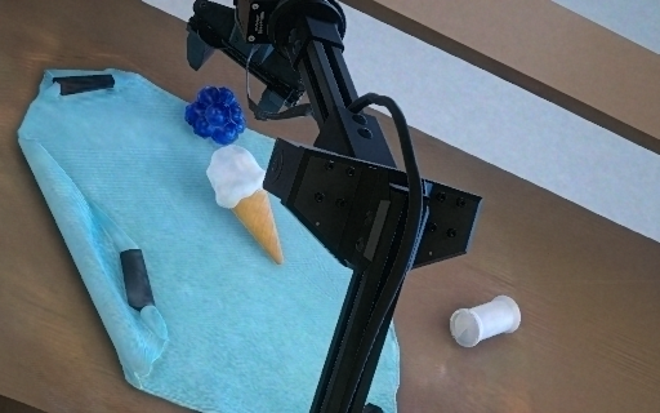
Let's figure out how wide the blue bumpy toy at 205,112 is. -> Approximately 4 centimetres.
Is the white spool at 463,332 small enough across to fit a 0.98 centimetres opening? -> No
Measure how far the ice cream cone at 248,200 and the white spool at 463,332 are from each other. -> Looks like 19 centimetres.
